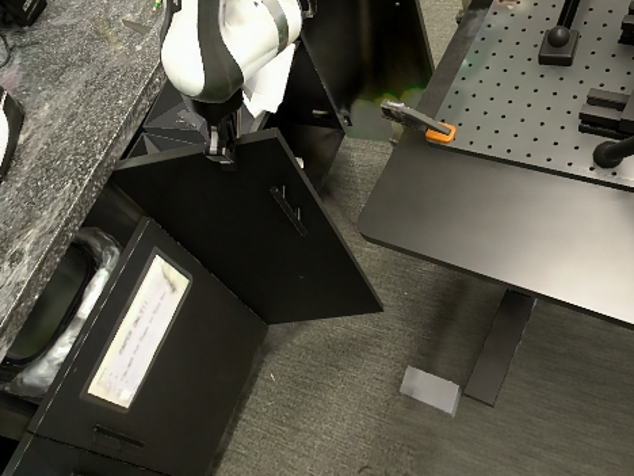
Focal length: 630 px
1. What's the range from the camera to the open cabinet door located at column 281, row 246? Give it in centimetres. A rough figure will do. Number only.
124
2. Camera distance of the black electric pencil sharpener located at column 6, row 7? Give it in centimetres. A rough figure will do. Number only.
117
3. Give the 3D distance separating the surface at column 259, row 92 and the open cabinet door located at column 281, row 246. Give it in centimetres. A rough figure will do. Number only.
49
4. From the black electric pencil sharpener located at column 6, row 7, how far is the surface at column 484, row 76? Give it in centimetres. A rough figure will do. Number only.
90
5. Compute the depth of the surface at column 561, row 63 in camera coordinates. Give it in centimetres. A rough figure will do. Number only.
85
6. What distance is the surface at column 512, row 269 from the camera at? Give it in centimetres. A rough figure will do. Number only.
76
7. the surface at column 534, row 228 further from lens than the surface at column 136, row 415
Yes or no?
no
